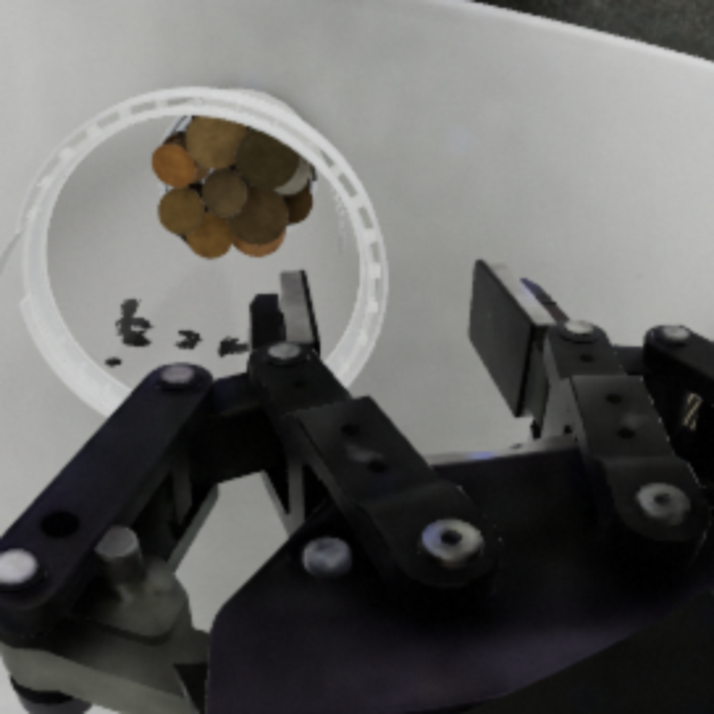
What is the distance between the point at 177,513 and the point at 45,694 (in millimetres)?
38

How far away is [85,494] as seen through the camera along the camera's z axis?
8.9 cm

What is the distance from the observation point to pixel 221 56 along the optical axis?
27.5cm

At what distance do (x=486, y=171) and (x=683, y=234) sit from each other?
0.113m

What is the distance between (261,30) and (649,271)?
0.223m

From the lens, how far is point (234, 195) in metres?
0.281

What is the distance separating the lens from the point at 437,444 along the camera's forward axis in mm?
379

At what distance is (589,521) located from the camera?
0.087 metres

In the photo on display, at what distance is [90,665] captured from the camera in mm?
74

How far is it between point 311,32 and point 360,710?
269 mm

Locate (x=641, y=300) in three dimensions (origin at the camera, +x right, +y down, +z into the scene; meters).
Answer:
(0.146, -0.023, 0.348)

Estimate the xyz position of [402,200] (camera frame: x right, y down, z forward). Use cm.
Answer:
(2.1, -6.9, 31.2)

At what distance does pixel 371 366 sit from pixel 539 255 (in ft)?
0.317

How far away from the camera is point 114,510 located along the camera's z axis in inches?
3.44

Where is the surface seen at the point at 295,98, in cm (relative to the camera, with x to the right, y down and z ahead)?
(-2.6, -10.9, 28.7)

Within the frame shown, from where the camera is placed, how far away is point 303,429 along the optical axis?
3.83 inches

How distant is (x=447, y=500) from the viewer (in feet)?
0.266
